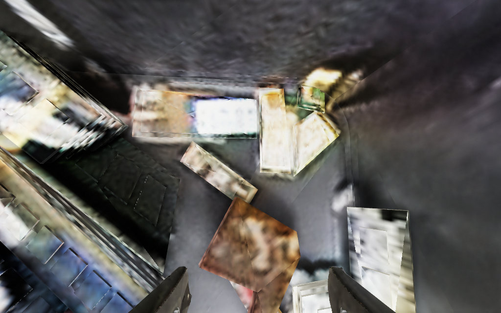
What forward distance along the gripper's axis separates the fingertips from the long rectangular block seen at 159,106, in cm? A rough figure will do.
about 4 cm

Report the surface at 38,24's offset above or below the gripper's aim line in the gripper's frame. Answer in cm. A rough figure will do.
up: 10 cm

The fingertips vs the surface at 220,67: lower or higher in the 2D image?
lower

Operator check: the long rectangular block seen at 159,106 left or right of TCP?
left

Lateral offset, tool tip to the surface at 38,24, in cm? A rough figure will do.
left: 8 cm

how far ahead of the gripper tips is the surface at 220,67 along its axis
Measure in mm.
about 42 mm

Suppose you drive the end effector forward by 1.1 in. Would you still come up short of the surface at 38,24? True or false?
false

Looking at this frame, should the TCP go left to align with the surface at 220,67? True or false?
true

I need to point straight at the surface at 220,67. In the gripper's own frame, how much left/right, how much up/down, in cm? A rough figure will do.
left: 2 cm / up: 9 cm

